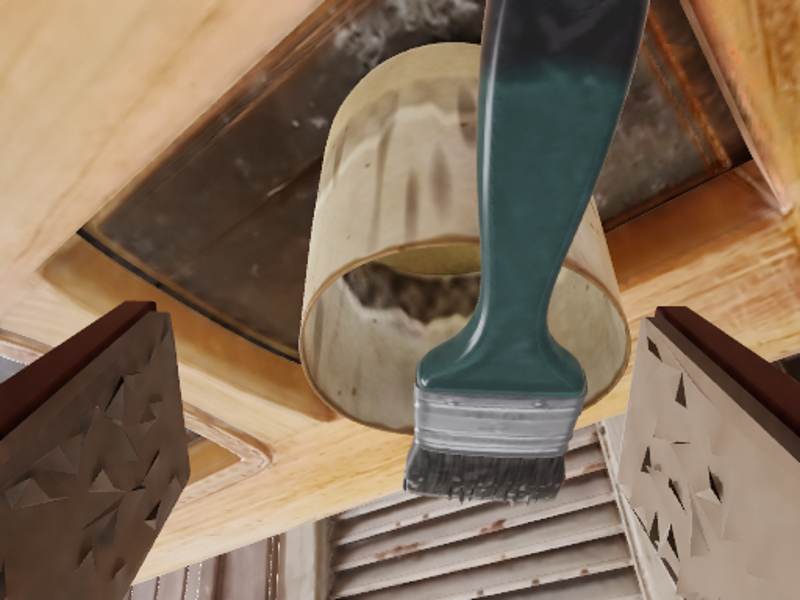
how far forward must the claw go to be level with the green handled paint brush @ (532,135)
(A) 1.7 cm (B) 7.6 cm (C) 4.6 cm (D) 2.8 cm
(C) 4.6 cm
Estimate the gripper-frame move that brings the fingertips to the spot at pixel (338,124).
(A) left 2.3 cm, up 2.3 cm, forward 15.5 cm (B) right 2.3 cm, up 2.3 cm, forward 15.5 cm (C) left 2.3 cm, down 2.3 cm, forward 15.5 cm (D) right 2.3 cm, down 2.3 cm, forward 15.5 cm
(A) left 2.3 cm, up 2.3 cm, forward 15.5 cm
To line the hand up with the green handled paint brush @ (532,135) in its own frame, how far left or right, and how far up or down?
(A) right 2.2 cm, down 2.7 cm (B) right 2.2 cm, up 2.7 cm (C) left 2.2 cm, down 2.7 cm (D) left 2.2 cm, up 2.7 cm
(B) right 2.2 cm, up 2.7 cm
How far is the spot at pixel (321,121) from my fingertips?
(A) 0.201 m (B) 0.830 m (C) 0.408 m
(A) 0.201 m
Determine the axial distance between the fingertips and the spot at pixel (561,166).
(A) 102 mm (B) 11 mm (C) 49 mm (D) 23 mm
(C) 49 mm
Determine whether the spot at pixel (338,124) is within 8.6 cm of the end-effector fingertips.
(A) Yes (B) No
(B) No
